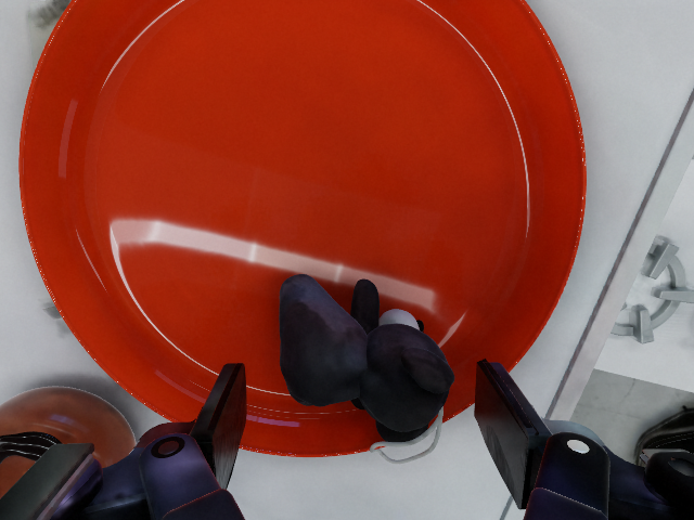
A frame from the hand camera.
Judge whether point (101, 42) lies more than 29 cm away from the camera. Nope.
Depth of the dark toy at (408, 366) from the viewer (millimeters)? Approx. 124 mm.
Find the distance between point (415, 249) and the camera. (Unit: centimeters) Approx. 15.8 cm.
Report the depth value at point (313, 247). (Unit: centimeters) Approx. 15.6 cm.
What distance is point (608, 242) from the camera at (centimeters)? Approx. 16.3 cm.
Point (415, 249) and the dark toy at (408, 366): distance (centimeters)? Approx. 5.0 cm.
